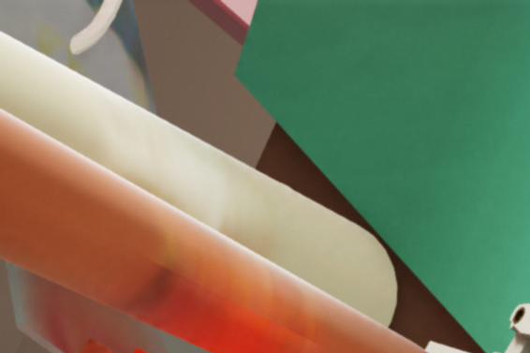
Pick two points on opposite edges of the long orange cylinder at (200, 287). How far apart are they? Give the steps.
Real size ≈ 3.7 cm
Endpoints: (173, 336), (228, 238)
Size in the image = sqrt((228 - 173)^2 + (336 - 238)^2) = 112 px
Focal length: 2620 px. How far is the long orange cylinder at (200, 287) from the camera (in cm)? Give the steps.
Depth = focal length * real size / size in the image = 2620 * 3.7 / 112 = 86.6 cm
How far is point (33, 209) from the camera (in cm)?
72.9
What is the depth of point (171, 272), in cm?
81.9
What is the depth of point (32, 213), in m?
0.730
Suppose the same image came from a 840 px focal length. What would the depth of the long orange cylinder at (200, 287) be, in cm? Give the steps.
Depth = focal length * real size / size in the image = 840 * 3.7 / 112 = 27.8 cm
